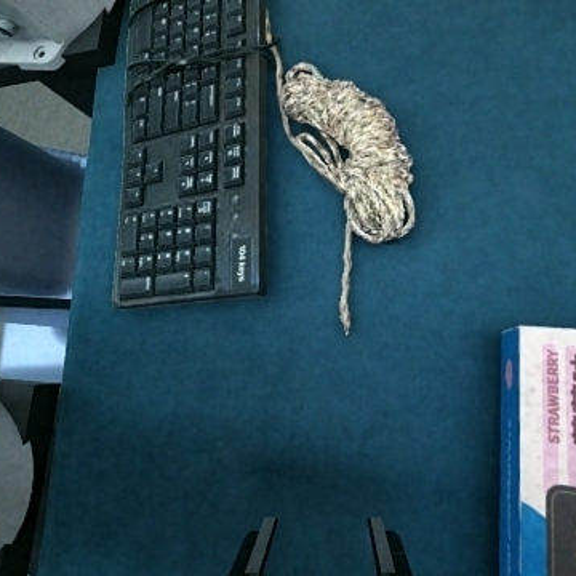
[request] How far in front of the end effector tip, along its axis, is the black keyboard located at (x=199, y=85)?
A: 15 centimetres
B: 31 centimetres
C: 67 centimetres
[reply] A
[request] how much do i slide the jaws over and up or down so they're lined up on the black keyboard
A: right by 12 centimetres, then down by 30 centimetres
B: left by 12 centimetres, then up by 30 centimetres
C: right by 12 centimetres, then up by 30 centimetres
D: left by 12 centimetres, then down by 30 centimetres
[reply] B
[request] Relative to the hand, does the beige rope hank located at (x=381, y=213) fall on the left or right?
A: left
B: right
[reply] B
[request] Left or right: where is pixel (x=188, y=152) relative to the jaws?
A: left
B: right
[reply] A
[request] Would the jaws have to travel up or down in the wrist-cam image to be aimed directly at the beige rope hank?
A: up
B: down
[reply] A
